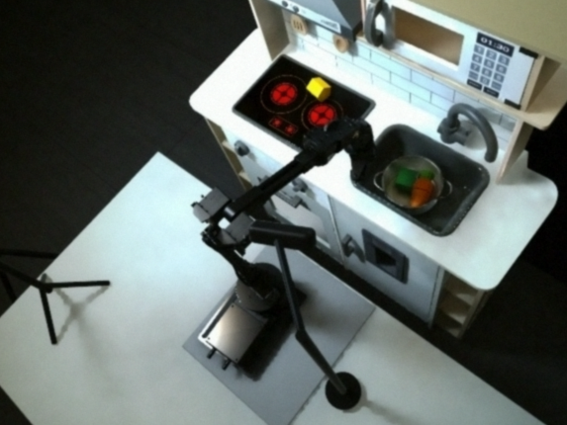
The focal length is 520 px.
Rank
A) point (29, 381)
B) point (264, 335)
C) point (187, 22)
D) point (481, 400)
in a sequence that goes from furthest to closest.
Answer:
1. point (187, 22)
2. point (29, 381)
3. point (264, 335)
4. point (481, 400)

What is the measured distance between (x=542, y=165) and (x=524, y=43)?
1053 mm

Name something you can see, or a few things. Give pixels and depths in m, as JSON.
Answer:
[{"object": "microwave door", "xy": [436, 35], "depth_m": 0.773}, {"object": "tap spout", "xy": [481, 125], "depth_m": 0.916}, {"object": "faucet", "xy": [456, 133], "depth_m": 1.028}]

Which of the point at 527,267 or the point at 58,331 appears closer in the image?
the point at 58,331

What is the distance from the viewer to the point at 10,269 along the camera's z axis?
1026 mm

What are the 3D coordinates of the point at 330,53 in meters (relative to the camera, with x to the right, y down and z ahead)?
(0.106, -0.361, 1.185)

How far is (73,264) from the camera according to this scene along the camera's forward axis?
1.26 meters

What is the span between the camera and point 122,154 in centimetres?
193.6

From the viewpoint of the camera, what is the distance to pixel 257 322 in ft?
3.45

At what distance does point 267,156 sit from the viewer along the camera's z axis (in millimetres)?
1153

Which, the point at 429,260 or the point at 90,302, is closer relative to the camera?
the point at 429,260

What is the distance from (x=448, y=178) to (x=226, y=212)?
535 mm

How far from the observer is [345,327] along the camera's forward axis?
1063 millimetres

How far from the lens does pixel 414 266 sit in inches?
43.52

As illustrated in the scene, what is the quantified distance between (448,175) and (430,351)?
1.189ft

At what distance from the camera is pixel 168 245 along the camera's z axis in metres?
1.23

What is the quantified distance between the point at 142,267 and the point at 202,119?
33.67 inches

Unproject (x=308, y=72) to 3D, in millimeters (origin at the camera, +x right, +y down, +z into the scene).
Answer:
(58, -325, 1213)
